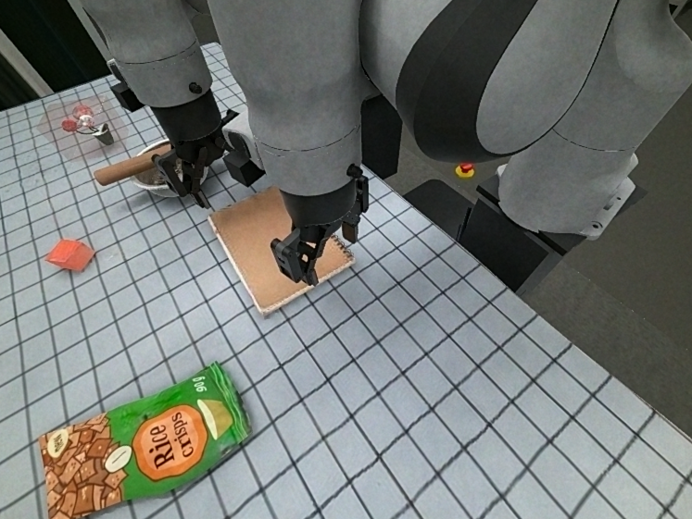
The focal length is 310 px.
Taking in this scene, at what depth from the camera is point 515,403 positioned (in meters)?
0.358

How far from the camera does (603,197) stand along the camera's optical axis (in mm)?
416

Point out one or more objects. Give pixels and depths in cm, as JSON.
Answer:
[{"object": "wooden stick", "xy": [108, 175], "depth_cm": 50.7}, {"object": "snack bag", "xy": [132, 455], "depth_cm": 32.3}, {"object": "orange block", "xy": [76, 260], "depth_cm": 47.7}, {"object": "transparent pinkish square", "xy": [73, 118], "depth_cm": 58.3}]

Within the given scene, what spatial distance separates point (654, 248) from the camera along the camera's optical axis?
127.4 cm

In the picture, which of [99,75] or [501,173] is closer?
[501,173]

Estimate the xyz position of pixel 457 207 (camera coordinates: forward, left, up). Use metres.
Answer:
(1.261, -0.445, 0.208)

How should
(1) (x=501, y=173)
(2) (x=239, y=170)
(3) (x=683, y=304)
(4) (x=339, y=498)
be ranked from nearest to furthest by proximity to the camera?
(2) (x=239, y=170)
(4) (x=339, y=498)
(1) (x=501, y=173)
(3) (x=683, y=304)

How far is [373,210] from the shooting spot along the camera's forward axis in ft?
1.737

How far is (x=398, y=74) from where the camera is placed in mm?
168

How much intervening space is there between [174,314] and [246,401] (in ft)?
0.553

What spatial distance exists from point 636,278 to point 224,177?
1488 millimetres

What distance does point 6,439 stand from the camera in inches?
14.28

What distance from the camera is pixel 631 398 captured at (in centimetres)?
35.6

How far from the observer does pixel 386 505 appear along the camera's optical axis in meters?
0.314

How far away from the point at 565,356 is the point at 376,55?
397 millimetres

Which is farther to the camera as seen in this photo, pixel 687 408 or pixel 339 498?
pixel 687 408

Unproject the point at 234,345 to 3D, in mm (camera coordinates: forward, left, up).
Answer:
(412, 146, -113)

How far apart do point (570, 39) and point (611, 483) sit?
0.402m
